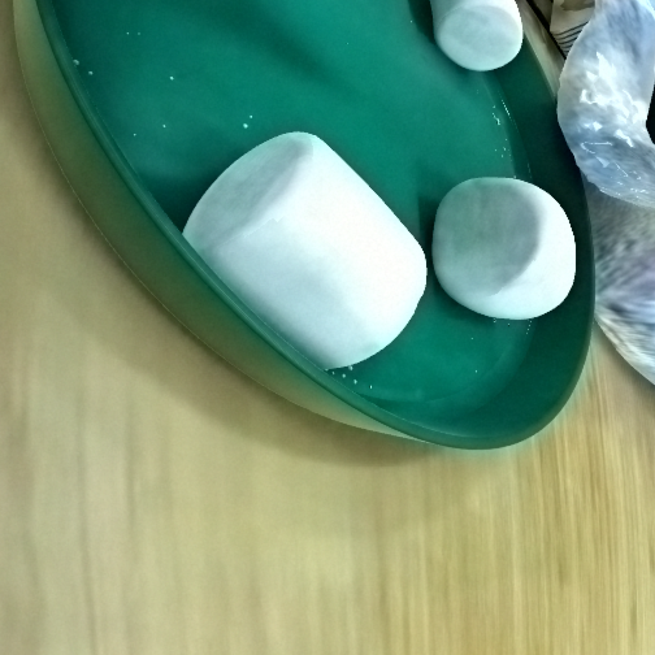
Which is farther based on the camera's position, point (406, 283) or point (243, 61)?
point (243, 61)

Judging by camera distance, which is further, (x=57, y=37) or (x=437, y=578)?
(x=437, y=578)

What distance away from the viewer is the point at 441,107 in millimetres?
173

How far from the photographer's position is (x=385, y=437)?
128mm

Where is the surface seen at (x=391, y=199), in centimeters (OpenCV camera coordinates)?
(1.4, -3.0, 14.1)

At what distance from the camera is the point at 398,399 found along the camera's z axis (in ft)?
0.419

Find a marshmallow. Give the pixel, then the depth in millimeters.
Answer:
(512, 221), 135 millimeters

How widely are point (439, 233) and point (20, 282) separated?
95mm

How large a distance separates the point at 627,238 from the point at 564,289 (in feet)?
0.220

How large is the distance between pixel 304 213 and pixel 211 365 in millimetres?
34

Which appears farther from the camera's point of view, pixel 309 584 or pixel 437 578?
pixel 437 578

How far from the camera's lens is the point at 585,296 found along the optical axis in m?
0.179

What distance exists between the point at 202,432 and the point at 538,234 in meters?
0.084

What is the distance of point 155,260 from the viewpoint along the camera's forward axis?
0.271 ft

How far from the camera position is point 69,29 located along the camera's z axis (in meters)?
0.093

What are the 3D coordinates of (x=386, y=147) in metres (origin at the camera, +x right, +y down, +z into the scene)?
(0.014, -0.043, 0.145)

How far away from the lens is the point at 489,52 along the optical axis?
185 mm

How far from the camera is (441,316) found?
14.5 centimetres
